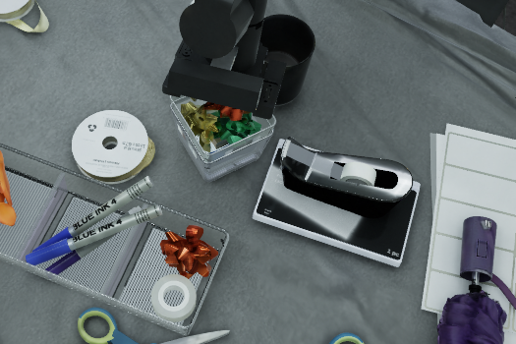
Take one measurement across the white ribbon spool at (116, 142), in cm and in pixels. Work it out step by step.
True size: about 10.1 cm
Opposite edges: (78, 166), (144, 126)
Size in pixels = sqrt((144 - 78)^2 + (166 - 126)^2) = 77 px
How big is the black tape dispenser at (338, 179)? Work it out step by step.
True size: about 15.1 cm
Opposite edges: (281, 166), (406, 195)
Size in pixels = sqrt((406 - 281)^2 + (195 - 166)^2) = 128 px
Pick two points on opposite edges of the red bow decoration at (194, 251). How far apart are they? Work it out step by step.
True size: about 6.0 cm
Opposite edges: (165, 261), (212, 246)
Size in pixels = sqrt((212 - 165)^2 + (261 - 246)^2) = 49 px
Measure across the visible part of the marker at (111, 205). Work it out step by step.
True size: about 12.0 cm
Opposite edges: (69, 233), (152, 179)
Size in pixels = sqrt((152 - 69)^2 + (233 - 179)^2) = 99 px
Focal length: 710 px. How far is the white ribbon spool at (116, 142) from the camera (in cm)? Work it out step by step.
Depth = focal length * true size / size in pixels = 710 * 10.1 / 77 = 93.1 cm
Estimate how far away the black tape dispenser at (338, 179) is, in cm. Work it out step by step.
Depth = focal length * true size / size in pixels = 710 * 15.1 / 128 = 83.8 cm
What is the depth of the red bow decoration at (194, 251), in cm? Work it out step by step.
Depth = focal length * true size / size in pixels = 710 * 6.0 / 49 = 86.9 cm
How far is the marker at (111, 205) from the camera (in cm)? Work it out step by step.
Depth = focal length * true size / size in pixels = 710 * 12.0 / 99 = 86.1 cm
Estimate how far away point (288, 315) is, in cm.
85.7
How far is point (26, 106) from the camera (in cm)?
97.7
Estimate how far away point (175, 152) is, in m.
0.952
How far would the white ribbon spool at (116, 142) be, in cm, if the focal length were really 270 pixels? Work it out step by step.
Depth = focal length * true size / size in pixels = 270 * 10.1 / 77 = 35.4 cm
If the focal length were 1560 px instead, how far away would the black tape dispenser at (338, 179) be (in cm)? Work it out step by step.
Depth = focal length * true size / size in pixels = 1560 * 15.1 / 128 = 184.0 cm
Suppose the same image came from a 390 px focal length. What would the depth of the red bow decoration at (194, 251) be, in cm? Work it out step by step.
Depth = focal length * true size / size in pixels = 390 * 6.0 / 49 = 47.8 cm
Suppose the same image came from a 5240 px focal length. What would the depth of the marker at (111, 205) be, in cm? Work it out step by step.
Depth = focal length * true size / size in pixels = 5240 * 12.0 / 99 = 635.2 cm
